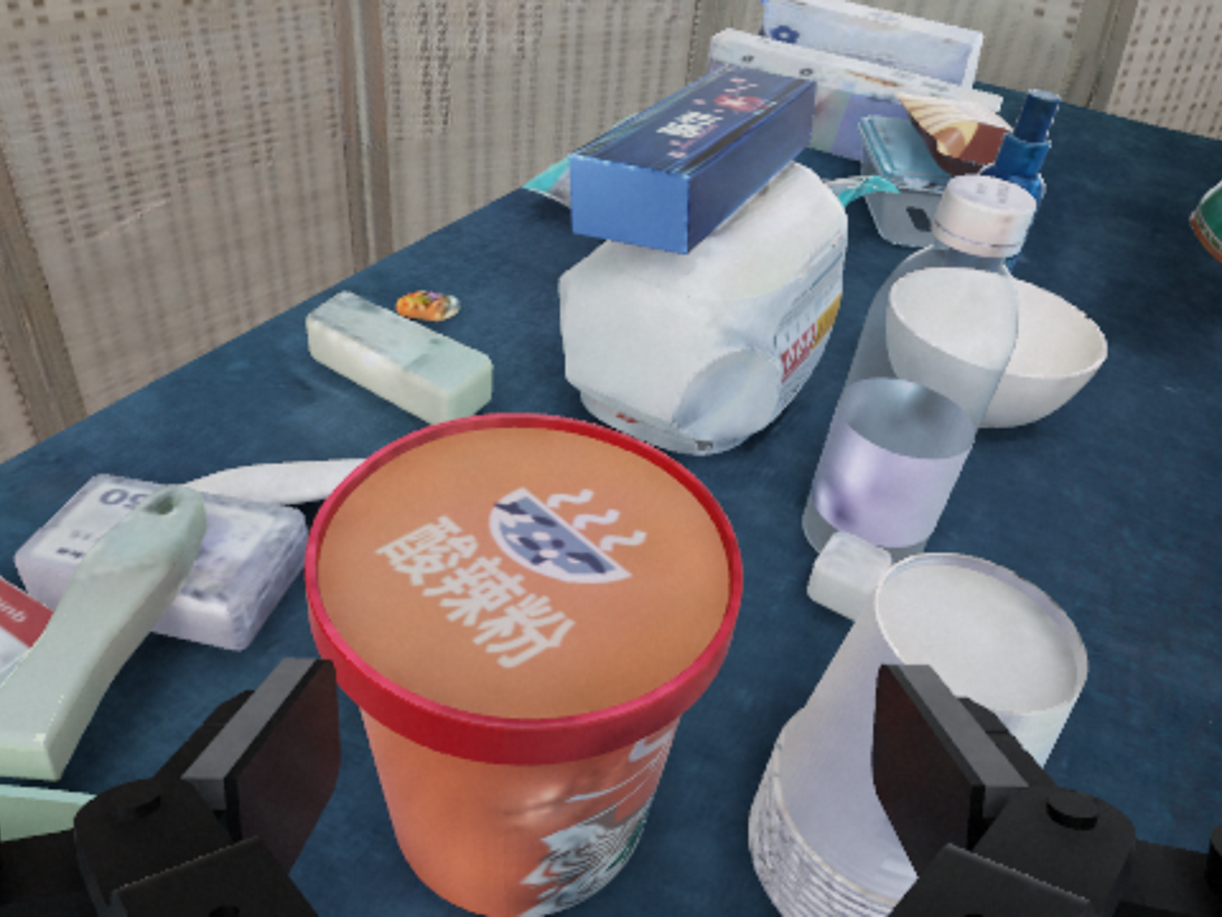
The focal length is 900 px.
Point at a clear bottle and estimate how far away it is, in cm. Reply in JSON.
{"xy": [899, 477], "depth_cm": 37.3}
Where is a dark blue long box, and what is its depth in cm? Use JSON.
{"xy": [686, 154], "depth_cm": 36.8}
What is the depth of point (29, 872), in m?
0.094
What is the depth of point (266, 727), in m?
0.117
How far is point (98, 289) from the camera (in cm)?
109.6
